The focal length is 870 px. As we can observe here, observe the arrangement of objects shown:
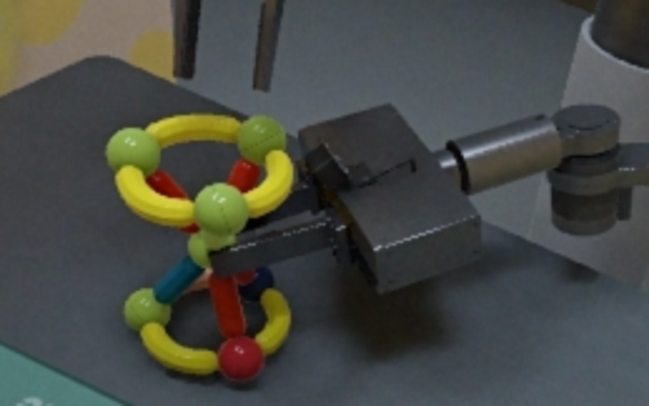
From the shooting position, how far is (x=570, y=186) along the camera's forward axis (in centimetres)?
71.4

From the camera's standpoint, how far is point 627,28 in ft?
2.80

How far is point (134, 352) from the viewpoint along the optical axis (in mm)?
683

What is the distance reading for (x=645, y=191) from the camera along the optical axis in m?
0.93

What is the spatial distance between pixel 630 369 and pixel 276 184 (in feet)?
1.11

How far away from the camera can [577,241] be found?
38.67 inches

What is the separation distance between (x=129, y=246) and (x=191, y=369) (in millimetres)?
176

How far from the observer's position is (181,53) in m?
0.56

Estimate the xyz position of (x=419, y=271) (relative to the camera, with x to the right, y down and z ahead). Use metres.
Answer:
(0.070, 0.050, 0.624)

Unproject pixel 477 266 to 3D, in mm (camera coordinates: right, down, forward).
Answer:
(143, 59, 793)

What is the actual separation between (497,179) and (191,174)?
334 mm

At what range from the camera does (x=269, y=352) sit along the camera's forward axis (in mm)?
669

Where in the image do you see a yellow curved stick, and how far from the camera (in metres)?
[266,201], 0.581 metres

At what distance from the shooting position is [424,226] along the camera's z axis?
61.0 centimetres

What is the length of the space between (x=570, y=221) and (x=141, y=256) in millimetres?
372
